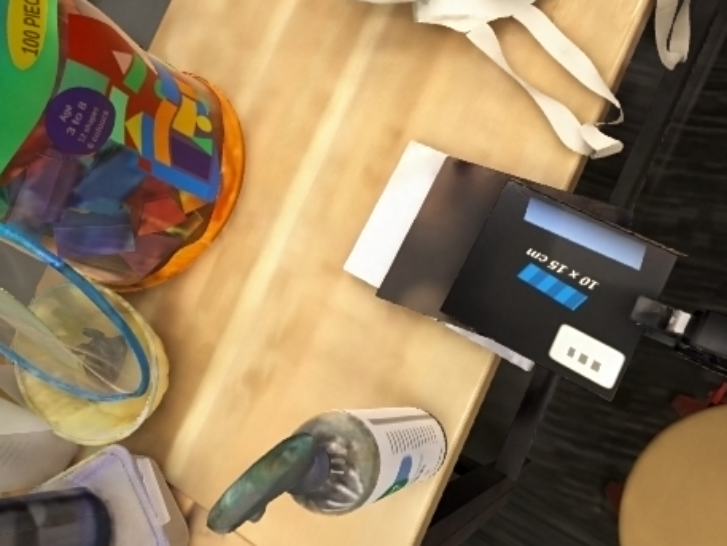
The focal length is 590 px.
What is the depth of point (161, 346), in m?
0.68
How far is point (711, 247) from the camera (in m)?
1.43
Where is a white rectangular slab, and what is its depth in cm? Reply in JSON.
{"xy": [403, 201], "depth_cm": 59.9}
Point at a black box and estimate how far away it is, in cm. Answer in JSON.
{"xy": [568, 292], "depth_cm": 49.7}
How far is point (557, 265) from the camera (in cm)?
50.3
